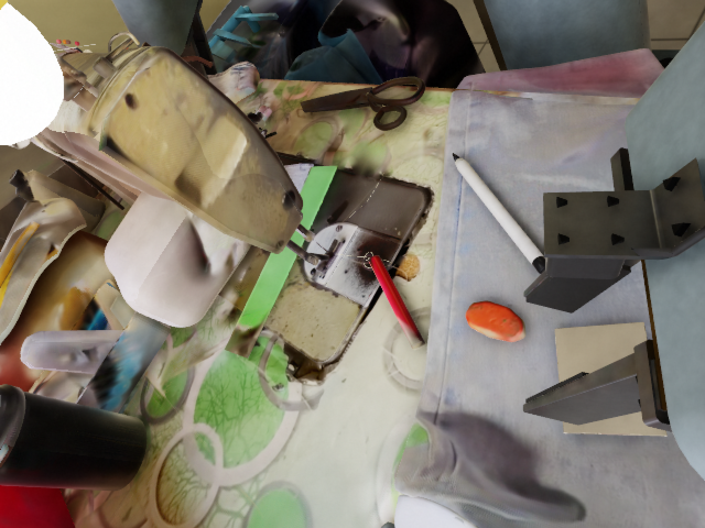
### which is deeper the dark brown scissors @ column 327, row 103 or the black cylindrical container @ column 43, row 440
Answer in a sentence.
Measured from the camera, the farther of the dark brown scissors @ column 327, row 103 and the black cylindrical container @ column 43, row 440 is the dark brown scissors.

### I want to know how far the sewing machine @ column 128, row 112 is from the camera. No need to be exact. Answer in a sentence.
Measured from the camera, the sewing machine @ column 128, row 112 is 25 cm away.

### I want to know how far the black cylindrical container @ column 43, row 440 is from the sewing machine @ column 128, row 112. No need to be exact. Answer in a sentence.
A string stretched from the black cylindrical container @ column 43, row 440 to the sewing machine @ column 128, row 112 would measure 28 cm.

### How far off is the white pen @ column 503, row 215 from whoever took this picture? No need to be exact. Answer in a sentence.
The camera's distance to the white pen @ column 503, row 215 comes out to 34 cm.

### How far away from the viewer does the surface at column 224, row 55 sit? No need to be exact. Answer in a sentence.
From the lens, the surface at column 224, row 55 is about 81 cm away.

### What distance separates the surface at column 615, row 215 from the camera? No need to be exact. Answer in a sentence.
The depth of the surface at column 615, row 215 is 15 cm.

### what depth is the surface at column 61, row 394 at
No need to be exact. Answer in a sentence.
The surface at column 61, row 394 lies at roughly 48 cm from the camera.

